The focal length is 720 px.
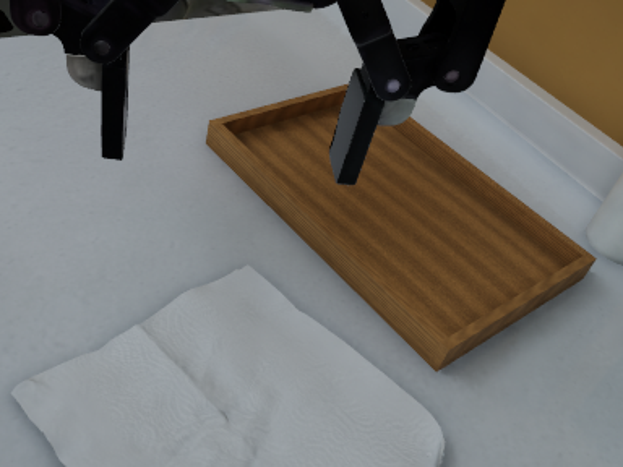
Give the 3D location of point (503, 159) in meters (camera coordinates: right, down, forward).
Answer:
(0.193, -0.074, 0.736)

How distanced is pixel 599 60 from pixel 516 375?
34.6cm

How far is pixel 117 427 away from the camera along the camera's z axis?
41.4 cm

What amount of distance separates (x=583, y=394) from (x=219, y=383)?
0.262 m

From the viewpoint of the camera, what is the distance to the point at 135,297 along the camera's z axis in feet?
1.630

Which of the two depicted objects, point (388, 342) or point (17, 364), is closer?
point (17, 364)

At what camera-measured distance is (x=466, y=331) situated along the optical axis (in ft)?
1.670

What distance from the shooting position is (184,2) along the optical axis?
89.2cm

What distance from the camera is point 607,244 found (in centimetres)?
64.5

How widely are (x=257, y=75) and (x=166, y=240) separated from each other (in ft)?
0.905

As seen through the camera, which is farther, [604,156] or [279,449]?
[604,156]

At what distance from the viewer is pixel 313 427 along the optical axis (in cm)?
44.3

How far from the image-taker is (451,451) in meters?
0.463

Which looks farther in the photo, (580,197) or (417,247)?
(580,197)

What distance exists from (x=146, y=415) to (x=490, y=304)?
0.910ft

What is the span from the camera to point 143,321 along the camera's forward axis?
47.7 centimetres

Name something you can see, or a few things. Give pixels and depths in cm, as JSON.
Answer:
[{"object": "wooden tray", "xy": [309, 221], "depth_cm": 56.6}]

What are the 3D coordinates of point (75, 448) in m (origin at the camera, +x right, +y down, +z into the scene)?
(-0.132, 0.121, 0.399)
